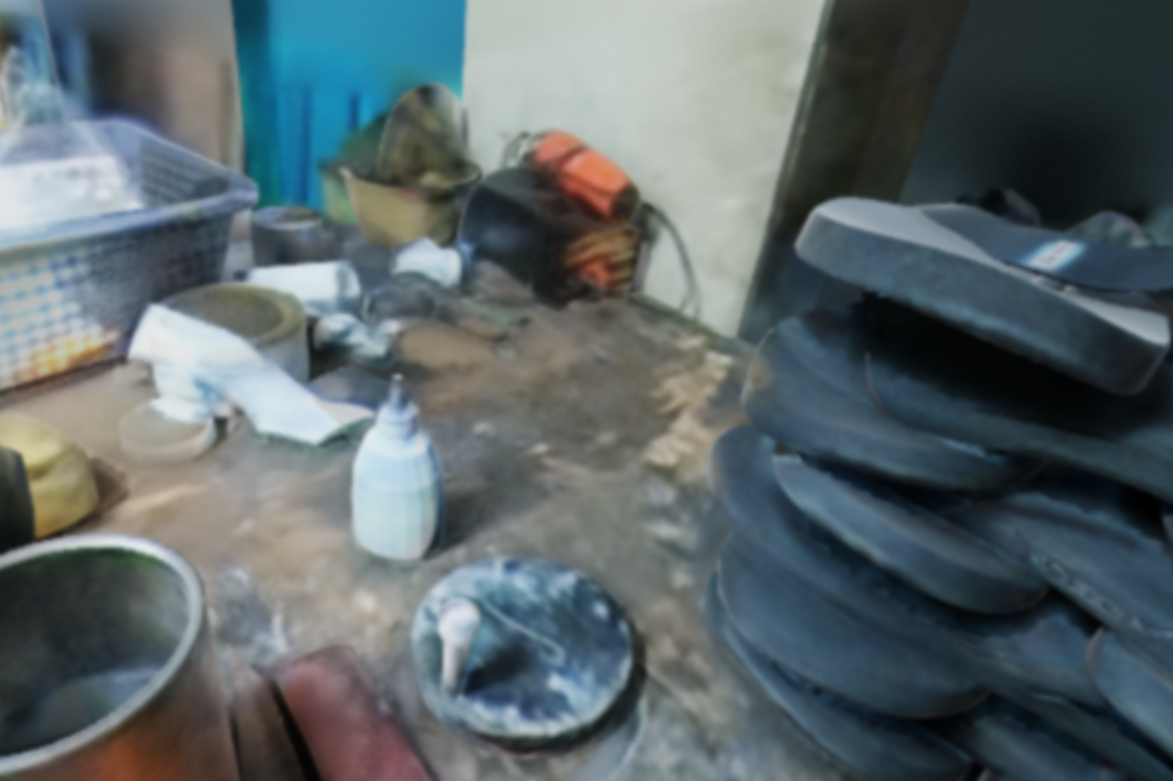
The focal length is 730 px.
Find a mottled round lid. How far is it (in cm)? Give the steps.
Position in the image: (485, 628)
Edges: (411, 656), (632, 656)
Span in the image = 632 − 411 = 221 px
True span ≈ 9.6 cm
Distance from the camera = focal length × true span / span in the image = 730 × 9.6 / 221 = 31.7 cm
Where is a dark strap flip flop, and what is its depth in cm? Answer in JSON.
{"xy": [1033, 302], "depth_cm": 17.9}
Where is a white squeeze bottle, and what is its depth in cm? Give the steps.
Position in the image: (407, 478)
Edges: (353, 484), (445, 484)
Span in the image = 445 − 353 = 92 px
True span ≈ 4.6 cm
Distance from the camera = focal length × true span / span in the image = 730 × 4.6 / 92 = 36.5 cm
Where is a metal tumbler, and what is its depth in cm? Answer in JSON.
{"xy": [13, 772], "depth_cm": 16.0}
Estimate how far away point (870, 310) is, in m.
0.315
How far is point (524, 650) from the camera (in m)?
0.316
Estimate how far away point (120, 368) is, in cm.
52.3
